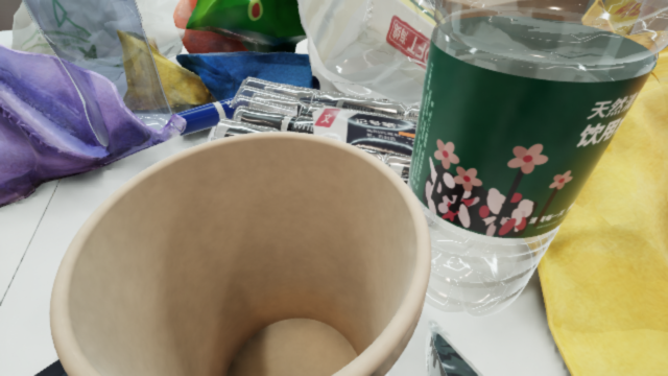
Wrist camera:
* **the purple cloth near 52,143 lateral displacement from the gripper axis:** Left 6 inches
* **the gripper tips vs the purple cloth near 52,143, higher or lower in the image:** Lower
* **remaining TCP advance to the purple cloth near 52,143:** 5 inches
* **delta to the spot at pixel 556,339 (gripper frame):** Right 4 inches, down 2 inches, forward 2 inches
